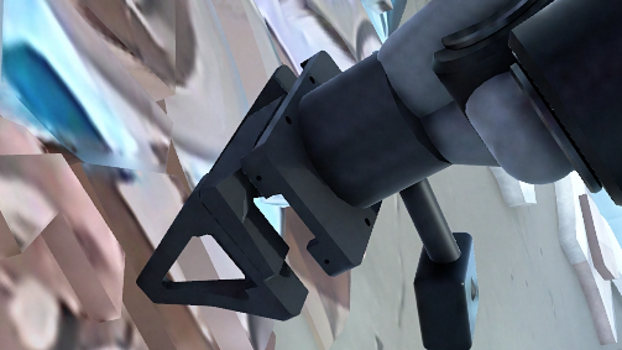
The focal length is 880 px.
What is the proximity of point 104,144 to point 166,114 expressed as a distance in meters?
0.06

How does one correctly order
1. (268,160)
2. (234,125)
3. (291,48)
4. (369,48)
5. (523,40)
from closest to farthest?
1. (523,40)
2. (268,160)
3. (234,125)
4. (291,48)
5. (369,48)

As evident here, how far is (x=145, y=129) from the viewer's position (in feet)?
1.50

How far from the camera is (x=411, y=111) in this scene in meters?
0.35

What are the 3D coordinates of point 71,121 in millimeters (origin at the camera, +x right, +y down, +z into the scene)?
(-111, -25, 407)

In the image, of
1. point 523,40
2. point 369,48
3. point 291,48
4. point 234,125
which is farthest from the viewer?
point 369,48

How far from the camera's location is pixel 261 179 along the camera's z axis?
13.67 inches

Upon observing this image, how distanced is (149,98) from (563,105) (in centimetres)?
27.8

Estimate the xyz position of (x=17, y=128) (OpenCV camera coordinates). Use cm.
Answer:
(-12.9, -2.1, 38.6)

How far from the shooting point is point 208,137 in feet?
1.71

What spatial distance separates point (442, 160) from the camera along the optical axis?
357 millimetres

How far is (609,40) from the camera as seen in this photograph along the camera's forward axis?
0.24m

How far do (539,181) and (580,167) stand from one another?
0.058 ft

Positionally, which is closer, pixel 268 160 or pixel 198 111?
pixel 268 160

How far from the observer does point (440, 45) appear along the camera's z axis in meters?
0.32

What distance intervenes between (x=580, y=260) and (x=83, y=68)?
4.064 ft

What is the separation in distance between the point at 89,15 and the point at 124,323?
0.497 feet

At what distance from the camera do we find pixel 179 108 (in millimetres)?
501

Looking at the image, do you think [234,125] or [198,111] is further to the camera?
[234,125]

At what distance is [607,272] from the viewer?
1.58 m

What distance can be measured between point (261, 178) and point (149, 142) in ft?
0.42

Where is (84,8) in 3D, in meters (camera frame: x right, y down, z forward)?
(-0.111, -0.082, 0.430)

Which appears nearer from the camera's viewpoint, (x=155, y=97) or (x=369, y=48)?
(x=155, y=97)
